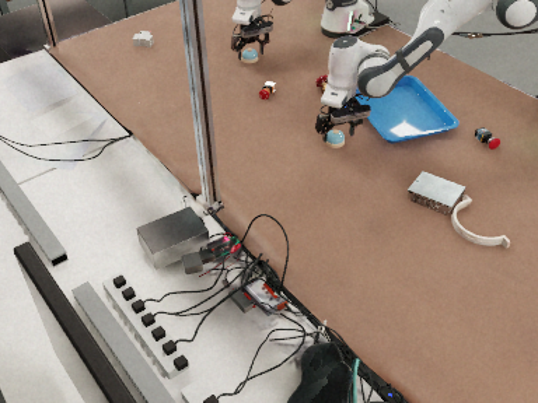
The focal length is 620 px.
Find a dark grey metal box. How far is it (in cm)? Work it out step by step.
Location: (187, 228)
Opposite edges: (143, 250), (204, 224)
Apparent span = sqrt((204 - 143)**2 + (250 - 224)**2) = 66 px
True span ~ 18.6 cm
Depth = focal length * true span / apparent span = 620 * 18.6 / 66 = 174.7 cm
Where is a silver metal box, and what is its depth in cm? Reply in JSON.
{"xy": [426, 182], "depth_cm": 181.1}
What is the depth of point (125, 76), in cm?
242.4
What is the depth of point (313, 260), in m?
1.677
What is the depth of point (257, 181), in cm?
192.6
